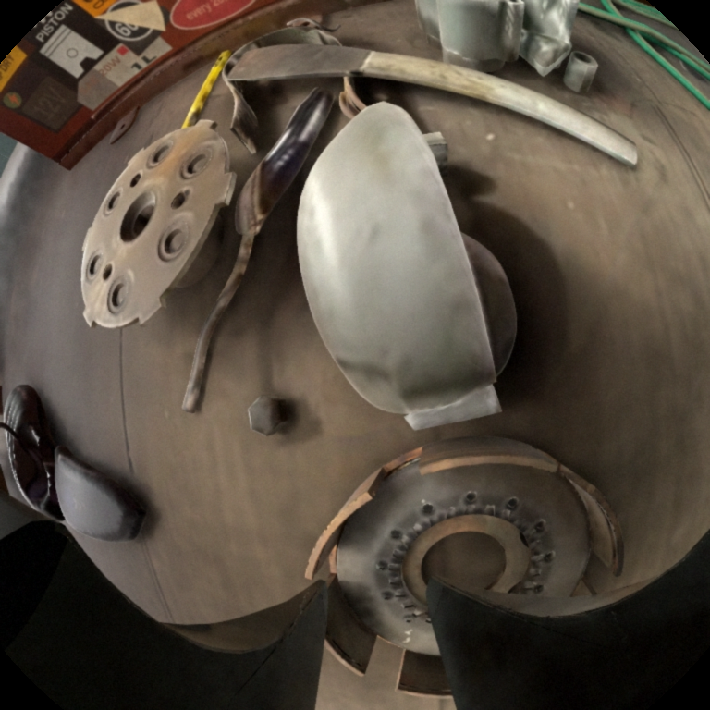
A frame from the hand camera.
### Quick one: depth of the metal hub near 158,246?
10.6 cm

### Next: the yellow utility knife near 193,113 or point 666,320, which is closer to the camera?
point 666,320

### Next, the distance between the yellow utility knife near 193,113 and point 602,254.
27.5 cm

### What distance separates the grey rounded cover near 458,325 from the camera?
6.3 cm

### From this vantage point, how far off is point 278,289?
13.8 cm

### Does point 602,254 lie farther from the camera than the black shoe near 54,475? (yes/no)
no

